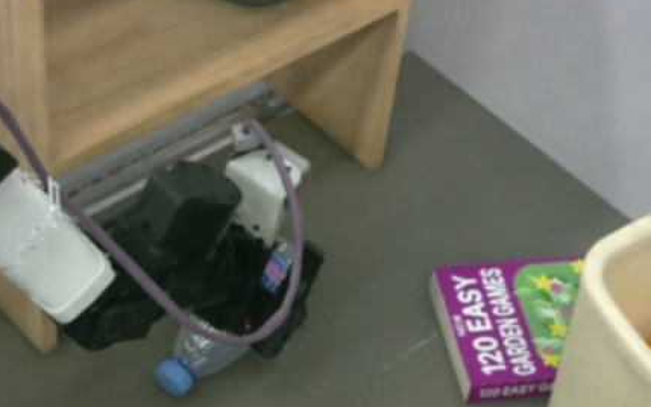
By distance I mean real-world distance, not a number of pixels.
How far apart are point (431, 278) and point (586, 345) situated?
1.049 feet

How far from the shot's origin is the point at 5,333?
1279 millimetres

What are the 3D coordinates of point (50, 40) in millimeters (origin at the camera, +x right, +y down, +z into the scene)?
(-227, -135, 1226)

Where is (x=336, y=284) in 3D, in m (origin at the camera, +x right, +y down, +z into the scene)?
(0.010, 0.074, 1.359)

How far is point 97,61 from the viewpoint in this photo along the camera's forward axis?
3.979 feet

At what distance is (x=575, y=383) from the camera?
1.077m

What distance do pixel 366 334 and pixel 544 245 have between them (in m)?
0.214

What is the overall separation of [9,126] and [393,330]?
0.521 meters

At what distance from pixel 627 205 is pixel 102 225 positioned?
59.3 cm

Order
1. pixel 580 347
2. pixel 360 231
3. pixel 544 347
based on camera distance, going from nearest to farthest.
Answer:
1. pixel 580 347
2. pixel 544 347
3. pixel 360 231

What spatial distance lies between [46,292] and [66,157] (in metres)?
0.180

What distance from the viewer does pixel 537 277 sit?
4.438 feet

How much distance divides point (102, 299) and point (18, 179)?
5.94 inches

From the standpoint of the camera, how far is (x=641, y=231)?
3.492 feet

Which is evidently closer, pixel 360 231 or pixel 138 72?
pixel 138 72

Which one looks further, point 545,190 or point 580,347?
point 545,190

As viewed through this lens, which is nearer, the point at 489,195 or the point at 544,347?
the point at 544,347

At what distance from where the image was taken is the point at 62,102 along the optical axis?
1174mm

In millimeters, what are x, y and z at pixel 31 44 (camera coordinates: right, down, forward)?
(-204, -110, 1027)

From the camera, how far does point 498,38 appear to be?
1501mm

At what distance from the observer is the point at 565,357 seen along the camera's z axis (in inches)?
42.91

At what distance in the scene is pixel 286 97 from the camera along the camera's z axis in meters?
1.527

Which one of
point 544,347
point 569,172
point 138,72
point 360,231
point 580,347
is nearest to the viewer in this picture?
point 580,347
